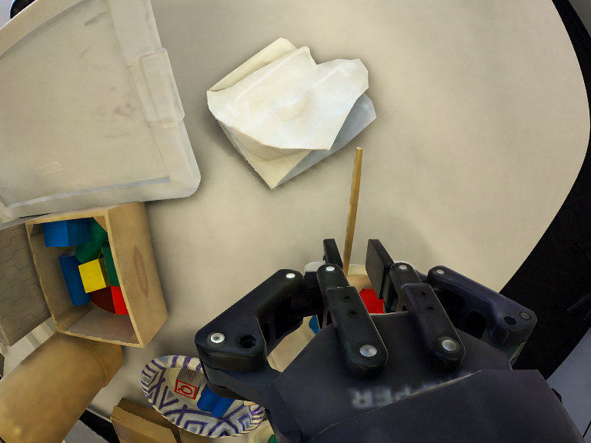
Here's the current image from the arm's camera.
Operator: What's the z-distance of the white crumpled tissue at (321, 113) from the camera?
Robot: 0.190 m.
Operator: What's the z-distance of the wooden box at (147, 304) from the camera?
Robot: 0.228 m.
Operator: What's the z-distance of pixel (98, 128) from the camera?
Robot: 0.171 m.
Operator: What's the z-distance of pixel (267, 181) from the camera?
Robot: 0.230 m.
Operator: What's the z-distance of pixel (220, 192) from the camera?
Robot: 0.241 m.
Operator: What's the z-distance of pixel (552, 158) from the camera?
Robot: 0.230 m.
